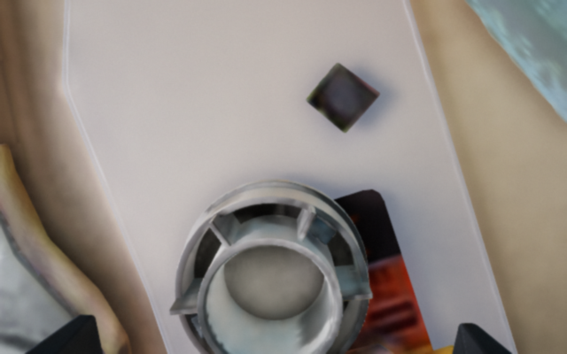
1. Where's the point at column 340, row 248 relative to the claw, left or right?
right
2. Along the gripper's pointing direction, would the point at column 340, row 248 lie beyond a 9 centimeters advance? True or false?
false
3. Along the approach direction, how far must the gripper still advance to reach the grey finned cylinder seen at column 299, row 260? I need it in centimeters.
4.0 centimeters
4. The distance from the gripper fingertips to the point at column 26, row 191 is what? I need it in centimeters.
8.9 centimeters
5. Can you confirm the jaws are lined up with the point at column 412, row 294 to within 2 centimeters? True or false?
false
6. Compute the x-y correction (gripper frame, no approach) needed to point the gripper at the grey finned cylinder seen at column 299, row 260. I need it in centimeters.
0.5 centimeters to the right and 1.1 centimeters down
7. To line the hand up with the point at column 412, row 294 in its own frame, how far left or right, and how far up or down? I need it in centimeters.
3.6 centimeters to the right and 2.1 centimeters down
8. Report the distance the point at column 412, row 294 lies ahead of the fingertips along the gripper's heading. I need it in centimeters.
3.8 centimeters
